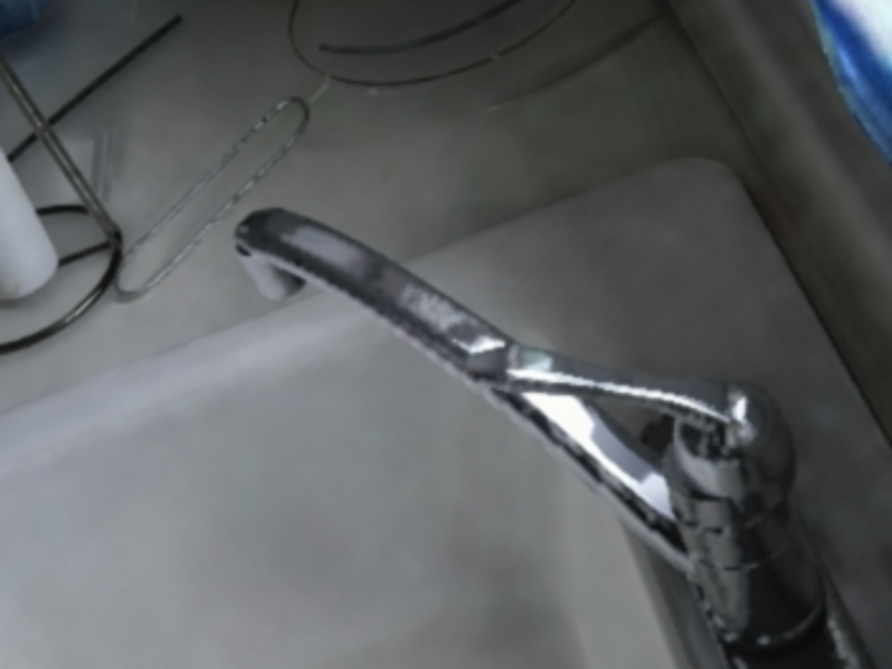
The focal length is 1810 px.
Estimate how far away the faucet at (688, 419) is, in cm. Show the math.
Physical size ~ 10.7 cm
Edges: (545, 349), (797, 473)
Size in the image = sqrt((797 - 545)**2 + (473 - 349)**2) = 281 px
Depth = focal length * physical size / size in the image = 1810 * 10.7 / 281 = 68.9 cm
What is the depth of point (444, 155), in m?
1.063
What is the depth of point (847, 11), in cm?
60.0
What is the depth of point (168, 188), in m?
1.122
